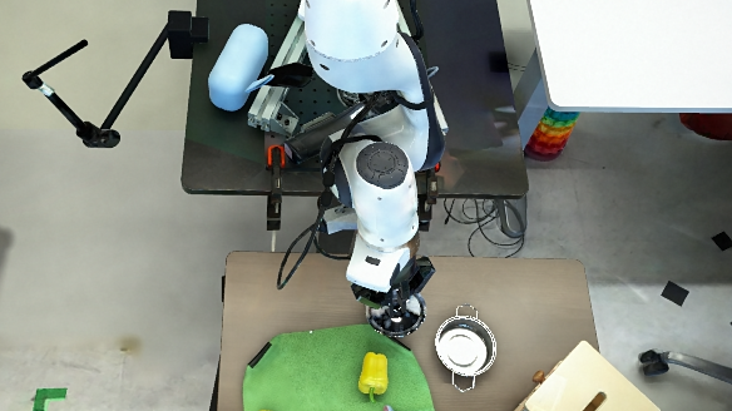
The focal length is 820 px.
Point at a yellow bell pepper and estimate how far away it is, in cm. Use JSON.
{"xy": [376, 380], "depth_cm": 126.6}
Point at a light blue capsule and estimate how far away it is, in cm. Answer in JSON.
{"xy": [251, 46], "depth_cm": 143.7}
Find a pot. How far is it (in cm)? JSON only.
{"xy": [460, 352], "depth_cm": 134.9}
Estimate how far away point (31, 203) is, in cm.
219.3
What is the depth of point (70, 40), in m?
2.475
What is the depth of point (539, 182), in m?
2.330
